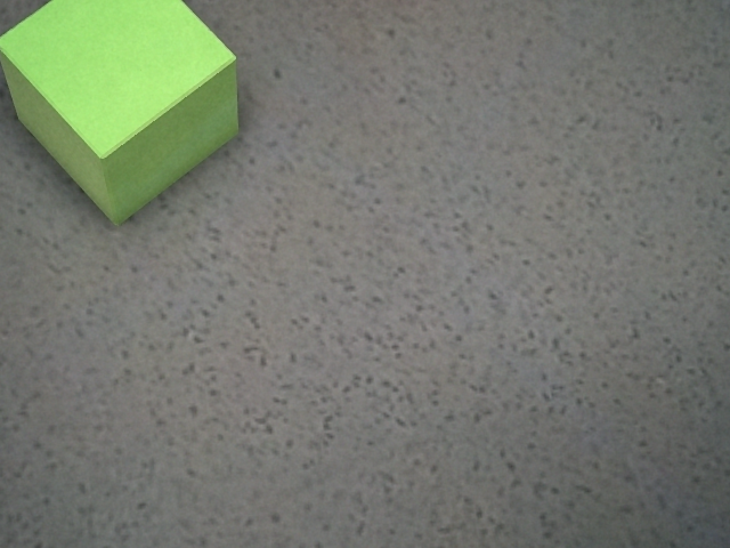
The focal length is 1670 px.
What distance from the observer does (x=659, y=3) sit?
62.4 cm

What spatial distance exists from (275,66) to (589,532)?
20.0 centimetres

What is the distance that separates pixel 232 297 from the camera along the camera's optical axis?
0.573 metres

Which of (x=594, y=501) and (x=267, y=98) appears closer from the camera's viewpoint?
(x=594, y=501)

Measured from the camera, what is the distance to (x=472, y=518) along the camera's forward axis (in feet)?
1.802

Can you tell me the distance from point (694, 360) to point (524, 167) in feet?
0.299

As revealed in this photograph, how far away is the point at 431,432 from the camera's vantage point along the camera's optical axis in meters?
0.559

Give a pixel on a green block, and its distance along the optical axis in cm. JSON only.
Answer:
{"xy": [140, 93], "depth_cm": 53.6}

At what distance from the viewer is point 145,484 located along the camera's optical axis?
54.8 centimetres

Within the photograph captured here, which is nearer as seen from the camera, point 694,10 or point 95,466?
point 95,466

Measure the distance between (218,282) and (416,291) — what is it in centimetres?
6.8

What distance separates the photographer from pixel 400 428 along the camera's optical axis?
55.9cm

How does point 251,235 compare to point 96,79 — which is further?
point 251,235

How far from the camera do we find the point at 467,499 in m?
0.552

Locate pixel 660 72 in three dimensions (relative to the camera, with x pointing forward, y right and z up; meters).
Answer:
(0.614, 0.109, 0.074)

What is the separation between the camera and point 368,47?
2.004 ft

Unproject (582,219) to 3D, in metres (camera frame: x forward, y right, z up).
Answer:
(0.590, 0.077, 0.019)

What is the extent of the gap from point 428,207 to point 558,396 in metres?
0.081
